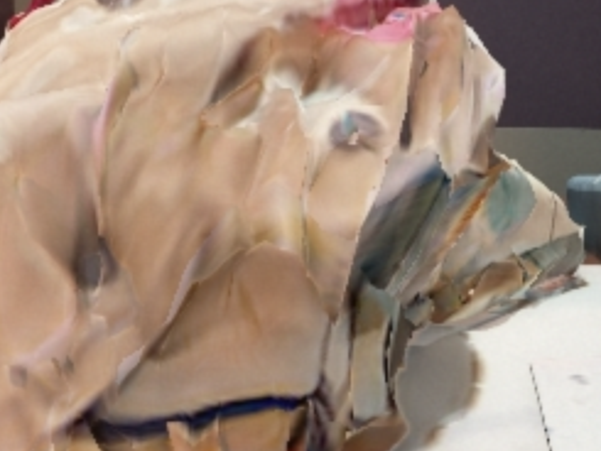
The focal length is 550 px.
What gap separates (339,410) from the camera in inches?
5.72

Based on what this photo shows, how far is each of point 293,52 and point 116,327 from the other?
0.09 metres

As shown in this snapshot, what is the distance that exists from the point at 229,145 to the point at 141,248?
36 mm

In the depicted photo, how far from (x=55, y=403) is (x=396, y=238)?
116 mm

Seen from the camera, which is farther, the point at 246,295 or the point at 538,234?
the point at 538,234

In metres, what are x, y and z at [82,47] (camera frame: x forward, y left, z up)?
(0.119, 0.051, 0.043)

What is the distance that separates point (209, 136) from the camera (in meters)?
0.14

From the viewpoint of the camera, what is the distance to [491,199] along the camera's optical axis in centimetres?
26.5

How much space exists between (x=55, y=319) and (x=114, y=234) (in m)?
0.03

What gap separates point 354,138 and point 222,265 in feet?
0.17

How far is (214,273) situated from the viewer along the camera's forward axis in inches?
5.96

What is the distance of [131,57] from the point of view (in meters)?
0.12

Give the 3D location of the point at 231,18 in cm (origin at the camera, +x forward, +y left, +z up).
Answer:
(13.6, 1.8, 5.4)

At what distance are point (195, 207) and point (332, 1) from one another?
0.07 metres

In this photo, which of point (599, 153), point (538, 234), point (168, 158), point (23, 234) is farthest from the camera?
point (599, 153)

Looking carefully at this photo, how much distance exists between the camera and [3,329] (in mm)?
110

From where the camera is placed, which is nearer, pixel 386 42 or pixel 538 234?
pixel 386 42

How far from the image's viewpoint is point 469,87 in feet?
0.54

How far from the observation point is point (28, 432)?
12.0cm

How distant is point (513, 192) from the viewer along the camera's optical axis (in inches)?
10.63

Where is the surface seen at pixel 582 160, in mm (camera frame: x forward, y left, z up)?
(1874, -1048, 272)

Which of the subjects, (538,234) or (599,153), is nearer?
(538,234)

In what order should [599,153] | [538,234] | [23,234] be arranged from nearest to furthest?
1. [23,234]
2. [538,234]
3. [599,153]
